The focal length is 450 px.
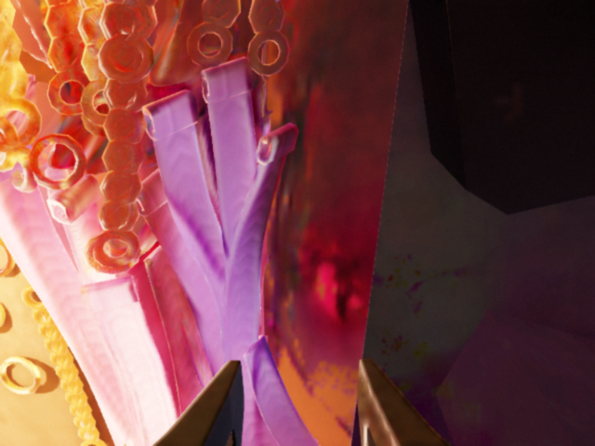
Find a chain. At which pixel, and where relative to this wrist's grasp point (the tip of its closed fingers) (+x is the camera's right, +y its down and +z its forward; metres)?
(75, 399), offset (-0.144, 0.076, 0.180)

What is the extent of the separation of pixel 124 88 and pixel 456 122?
0.609m

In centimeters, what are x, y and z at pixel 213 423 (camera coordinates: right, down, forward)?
(-1.4, 3.4, 7.6)

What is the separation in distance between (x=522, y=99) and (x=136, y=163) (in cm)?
64.0

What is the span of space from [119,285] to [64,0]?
110mm

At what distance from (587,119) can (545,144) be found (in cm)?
6.5

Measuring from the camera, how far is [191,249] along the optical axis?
199 mm

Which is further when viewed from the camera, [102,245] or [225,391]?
[102,245]

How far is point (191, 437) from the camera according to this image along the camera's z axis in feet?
0.234

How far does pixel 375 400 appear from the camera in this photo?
3.30 inches

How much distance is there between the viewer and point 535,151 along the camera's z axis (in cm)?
68.3

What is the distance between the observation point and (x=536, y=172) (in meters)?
0.697

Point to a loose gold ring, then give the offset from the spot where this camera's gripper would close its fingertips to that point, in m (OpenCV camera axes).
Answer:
[20,391], offset (-0.177, 0.070, 0.177)

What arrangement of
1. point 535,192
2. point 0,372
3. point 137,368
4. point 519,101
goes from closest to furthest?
point 137,368, point 0,372, point 519,101, point 535,192

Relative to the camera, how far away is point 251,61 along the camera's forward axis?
17.7cm

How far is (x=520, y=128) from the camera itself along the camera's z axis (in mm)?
668

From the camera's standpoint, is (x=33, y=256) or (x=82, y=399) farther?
(x=82, y=399)

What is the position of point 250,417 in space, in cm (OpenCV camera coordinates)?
(-2.7, 11.1, 25.4)

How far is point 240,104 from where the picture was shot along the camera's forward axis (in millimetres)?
187
